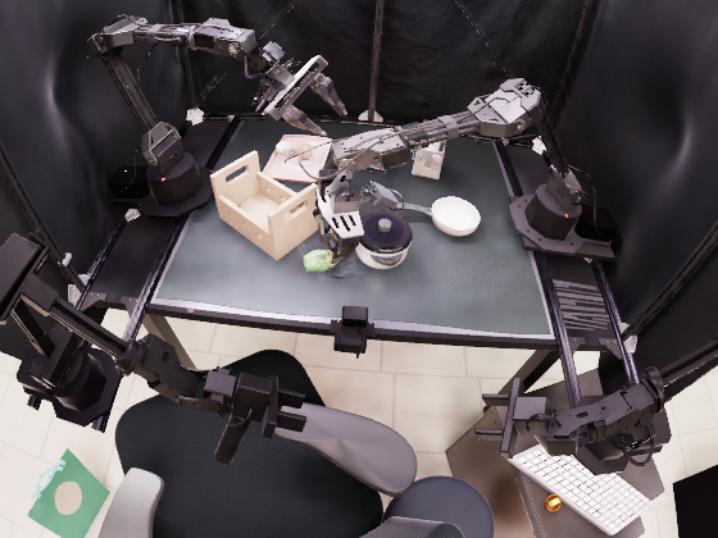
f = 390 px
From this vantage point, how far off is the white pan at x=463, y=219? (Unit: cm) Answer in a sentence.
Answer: It's 93.4cm away.
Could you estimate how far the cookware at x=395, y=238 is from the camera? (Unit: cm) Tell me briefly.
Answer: 77.9cm or so.
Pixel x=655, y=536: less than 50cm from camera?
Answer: No.
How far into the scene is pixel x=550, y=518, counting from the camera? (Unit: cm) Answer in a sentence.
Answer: That's 70.6cm.
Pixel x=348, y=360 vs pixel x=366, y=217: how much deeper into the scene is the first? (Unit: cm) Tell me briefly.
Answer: 69.2cm behind.
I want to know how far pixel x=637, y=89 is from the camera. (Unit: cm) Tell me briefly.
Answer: 71.9cm or so.
